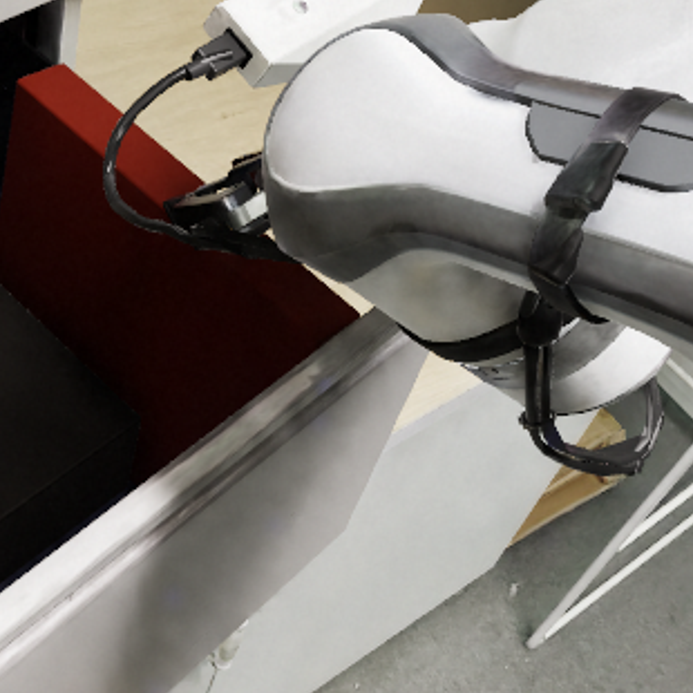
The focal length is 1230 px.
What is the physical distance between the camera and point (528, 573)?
2.064m

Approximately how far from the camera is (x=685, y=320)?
311 millimetres

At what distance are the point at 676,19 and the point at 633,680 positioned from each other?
170.1 centimetres

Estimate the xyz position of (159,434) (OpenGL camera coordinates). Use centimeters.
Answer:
(-12.6, -5.9, -83.1)

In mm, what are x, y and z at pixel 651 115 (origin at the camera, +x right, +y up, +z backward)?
(82, 63, -336)

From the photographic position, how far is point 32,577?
52.0 cm

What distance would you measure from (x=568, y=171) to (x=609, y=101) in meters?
0.025

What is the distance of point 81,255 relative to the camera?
31.41 inches

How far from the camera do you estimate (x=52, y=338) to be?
0.839m

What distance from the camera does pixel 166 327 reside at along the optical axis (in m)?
0.772

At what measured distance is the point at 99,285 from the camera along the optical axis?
79.9cm

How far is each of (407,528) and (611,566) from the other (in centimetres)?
81.1

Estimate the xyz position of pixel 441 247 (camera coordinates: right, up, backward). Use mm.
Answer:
(29, 31, -378)

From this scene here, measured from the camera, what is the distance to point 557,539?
211.9 cm

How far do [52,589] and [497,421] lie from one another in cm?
85.4

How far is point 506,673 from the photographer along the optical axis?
1.941 metres
